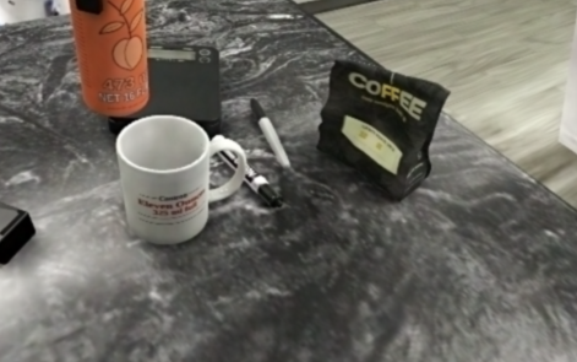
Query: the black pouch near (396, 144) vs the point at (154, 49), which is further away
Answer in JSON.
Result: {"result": "point at (154, 49)"}
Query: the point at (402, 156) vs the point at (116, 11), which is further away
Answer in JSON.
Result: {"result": "point at (402, 156)"}
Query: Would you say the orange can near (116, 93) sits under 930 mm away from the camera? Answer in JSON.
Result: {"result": true}
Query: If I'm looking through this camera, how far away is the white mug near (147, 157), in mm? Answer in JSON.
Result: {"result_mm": 541}
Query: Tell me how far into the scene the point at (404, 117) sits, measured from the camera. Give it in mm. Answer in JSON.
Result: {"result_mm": 555}
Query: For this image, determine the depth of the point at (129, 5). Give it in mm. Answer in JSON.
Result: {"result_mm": 498}
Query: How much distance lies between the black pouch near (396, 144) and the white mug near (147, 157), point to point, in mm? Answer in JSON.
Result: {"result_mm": 257}
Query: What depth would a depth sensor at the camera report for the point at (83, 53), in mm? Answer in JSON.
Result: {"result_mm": 524}
